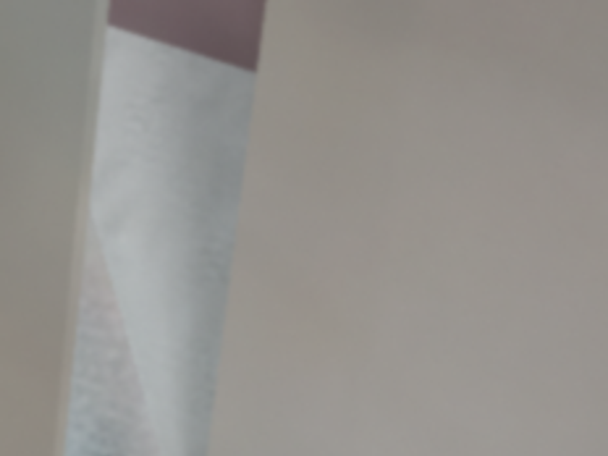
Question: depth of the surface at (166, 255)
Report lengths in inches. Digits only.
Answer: 26.4

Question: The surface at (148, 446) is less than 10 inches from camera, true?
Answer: nope

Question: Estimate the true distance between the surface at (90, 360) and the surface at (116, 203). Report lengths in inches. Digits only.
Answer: 1.9

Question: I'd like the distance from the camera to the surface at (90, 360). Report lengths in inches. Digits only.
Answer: 25.6

